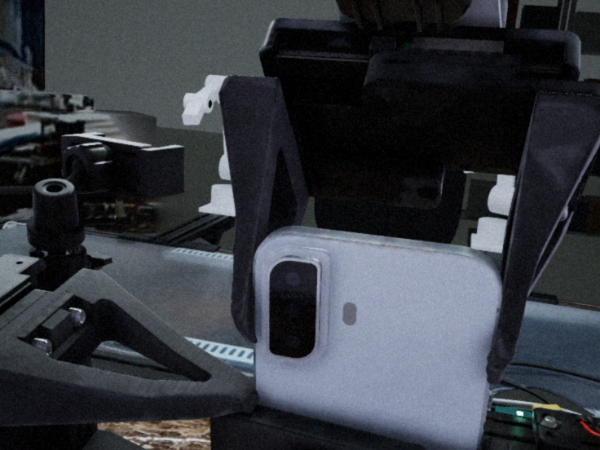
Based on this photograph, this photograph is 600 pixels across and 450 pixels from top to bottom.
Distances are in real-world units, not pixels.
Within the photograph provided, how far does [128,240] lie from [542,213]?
1087mm

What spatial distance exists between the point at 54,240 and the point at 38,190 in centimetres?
2.4

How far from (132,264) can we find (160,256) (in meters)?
0.067

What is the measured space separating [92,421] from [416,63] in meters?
0.145

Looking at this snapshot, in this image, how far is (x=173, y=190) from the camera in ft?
1.128

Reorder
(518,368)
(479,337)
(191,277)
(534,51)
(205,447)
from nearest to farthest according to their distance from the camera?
(479,337) < (534,51) < (205,447) < (518,368) < (191,277)

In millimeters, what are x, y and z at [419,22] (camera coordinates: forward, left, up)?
(172, -31, 52)

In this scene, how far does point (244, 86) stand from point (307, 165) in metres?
0.050

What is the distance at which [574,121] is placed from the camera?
184 mm

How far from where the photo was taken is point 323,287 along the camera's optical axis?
18.9 centimetres

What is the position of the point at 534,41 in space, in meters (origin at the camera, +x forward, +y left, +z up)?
(0.202, -0.071, 0.056)

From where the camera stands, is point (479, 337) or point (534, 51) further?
point (534, 51)

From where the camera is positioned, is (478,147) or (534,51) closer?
(534,51)

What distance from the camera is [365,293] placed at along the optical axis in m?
0.188

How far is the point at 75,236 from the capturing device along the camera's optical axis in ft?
1.042

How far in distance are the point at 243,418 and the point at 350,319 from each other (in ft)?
0.153

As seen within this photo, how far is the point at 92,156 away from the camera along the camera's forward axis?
0.329 meters

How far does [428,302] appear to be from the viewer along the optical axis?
0.183 metres

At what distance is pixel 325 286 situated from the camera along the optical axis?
0.189 meters

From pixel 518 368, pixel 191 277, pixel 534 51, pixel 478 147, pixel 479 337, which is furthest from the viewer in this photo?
pixel 191 277

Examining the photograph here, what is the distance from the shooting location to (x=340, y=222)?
208.9 cm

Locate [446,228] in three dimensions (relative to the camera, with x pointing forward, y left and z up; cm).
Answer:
(201.3, -44.5, -1.1)

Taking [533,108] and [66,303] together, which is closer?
[533,108]
